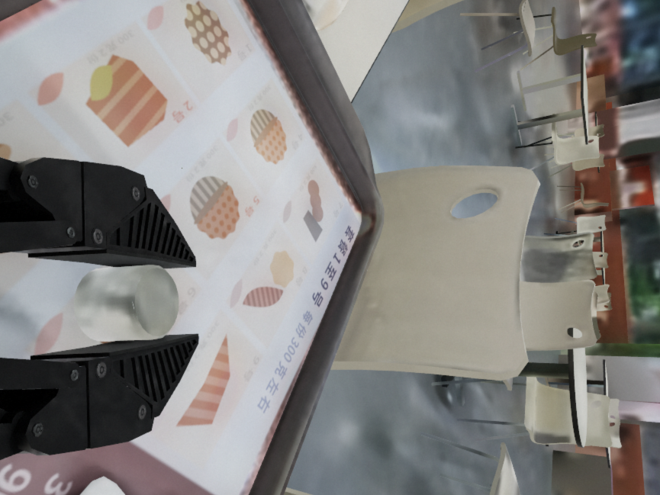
The point at <174, 99> and the point at <114, 356>: which is further from the camera?
Options: the point at <174, 99> | the point at <114, 356>
the point at <174, 99>
Using depth, how far is the point at <35, 486> from the point at <59, 109>?
Options: 10.6 in | 6.4 in | 3.9 in | 2.4 in
6.4 in
Camera-to-point at <127, 432> range?
Options: 2.8 in | 5.7 in
5.7 in
Which is farther away in this picture, the point at <88, 177> or the point at <200, 176>?
Options: the point at <88, 177> | the point at <200, 176>
the point at <200, 176>
What distance is the point at <35, 486> from the camera at?
Options: 15.6 in | 7.5 in
7.5 in
How far do you reckon the point at <127, 432> is from the point at <174, 99>?
Options: 14.1 in | 2.3 in | 7.7 in | 4.2 in
7.7 in
Quick sanity check: the point at <59, 109> more than 11 in out from the camera?
Options: No | Yes
No
